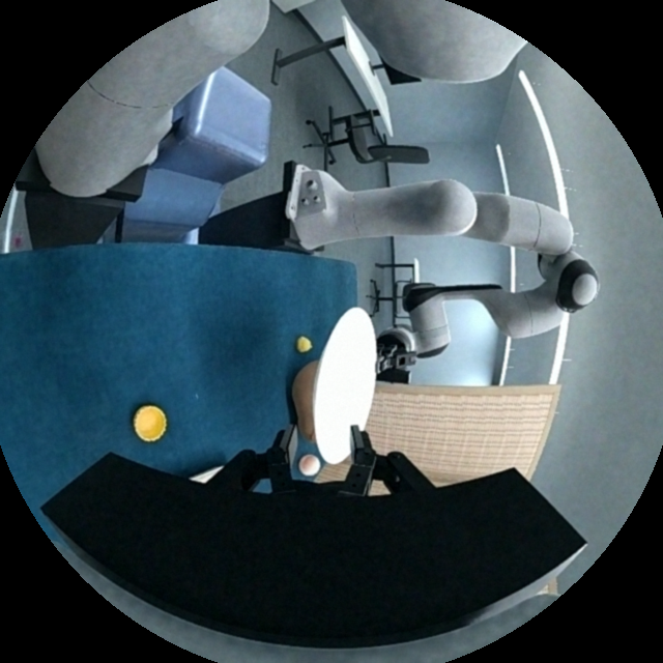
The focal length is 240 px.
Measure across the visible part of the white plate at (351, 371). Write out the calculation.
Physical size ≈ 19.1 cm
Edge pixels: (331, 463), (357, 307)
Apparent size = √((357 − 331)² + (463 − 307)²) = 158 px
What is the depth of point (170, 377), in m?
0.28
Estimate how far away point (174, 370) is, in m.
0.29
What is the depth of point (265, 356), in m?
0.48
